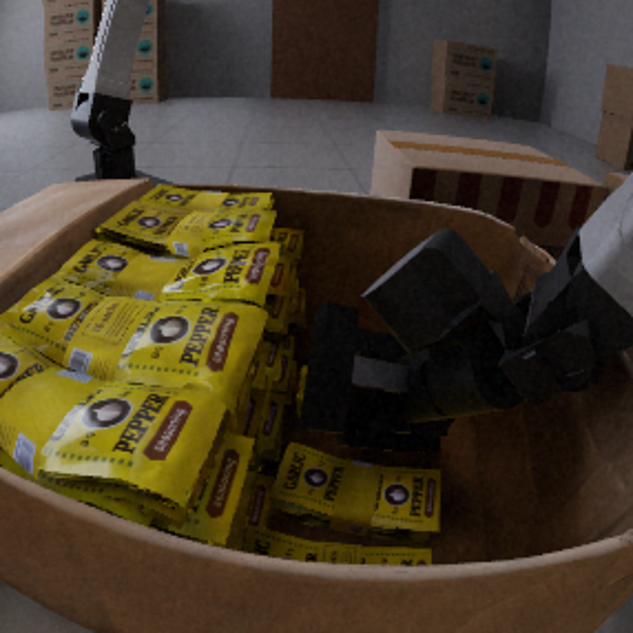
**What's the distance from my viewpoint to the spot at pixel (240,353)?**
0.212 meters

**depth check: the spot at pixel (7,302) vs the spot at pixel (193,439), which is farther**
the spot at pixel (7,302)

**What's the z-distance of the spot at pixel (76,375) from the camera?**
0.196 meters

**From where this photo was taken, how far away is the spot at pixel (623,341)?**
0.176 meters

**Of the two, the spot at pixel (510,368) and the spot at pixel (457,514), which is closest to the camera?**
the spot at pixel (510,368)

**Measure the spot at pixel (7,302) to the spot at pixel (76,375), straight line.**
0.090 meters

